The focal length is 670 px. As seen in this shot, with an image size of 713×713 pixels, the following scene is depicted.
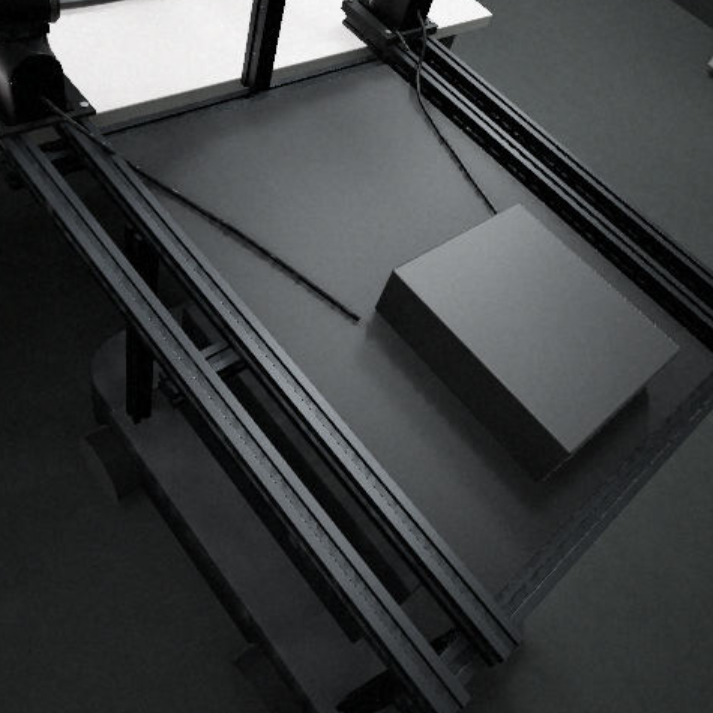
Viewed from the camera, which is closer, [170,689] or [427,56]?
[427,56]

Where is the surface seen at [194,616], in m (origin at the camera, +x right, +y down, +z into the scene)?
(-0.294, 0.469, 1.255)

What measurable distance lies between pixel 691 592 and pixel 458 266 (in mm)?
1208

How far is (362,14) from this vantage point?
1.050m

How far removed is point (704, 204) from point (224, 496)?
2.152 m

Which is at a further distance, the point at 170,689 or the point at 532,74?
the point at 532,74

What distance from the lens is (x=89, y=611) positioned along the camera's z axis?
121.4 cm

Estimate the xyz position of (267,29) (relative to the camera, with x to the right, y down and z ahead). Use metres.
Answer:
(-0.116, -0.429, 0.858)

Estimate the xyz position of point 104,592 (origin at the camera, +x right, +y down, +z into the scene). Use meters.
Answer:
(-0.452, 0.421, 1.237)

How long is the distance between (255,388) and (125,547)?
55.8 centimetres

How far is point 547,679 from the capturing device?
1364 mm

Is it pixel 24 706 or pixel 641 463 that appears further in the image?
pixel 24 706

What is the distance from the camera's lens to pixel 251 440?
62.1 cm

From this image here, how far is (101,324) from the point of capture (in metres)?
1.528

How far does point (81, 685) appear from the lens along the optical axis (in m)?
1.153

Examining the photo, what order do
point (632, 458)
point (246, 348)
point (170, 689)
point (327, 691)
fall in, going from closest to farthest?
point (246, 348) → point (632, 458) → point (327, 691) → point (170, 689)

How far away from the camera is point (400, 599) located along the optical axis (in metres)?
0.863

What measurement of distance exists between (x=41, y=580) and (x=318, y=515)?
85.7 centimetres

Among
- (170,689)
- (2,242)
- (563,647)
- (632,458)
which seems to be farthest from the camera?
(2,242)

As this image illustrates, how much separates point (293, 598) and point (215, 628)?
0.268 metres

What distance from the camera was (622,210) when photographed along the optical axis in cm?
96.5

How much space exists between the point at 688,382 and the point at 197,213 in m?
0.630

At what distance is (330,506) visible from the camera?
0.893 meters
